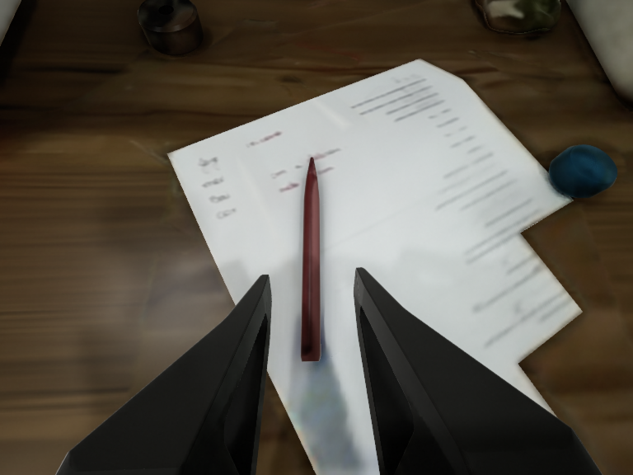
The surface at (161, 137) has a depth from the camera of 18.8 centimetres.
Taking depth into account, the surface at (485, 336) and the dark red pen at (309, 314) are 9.1 centimetres apart.
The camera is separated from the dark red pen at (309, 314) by 14.2 centimetres.
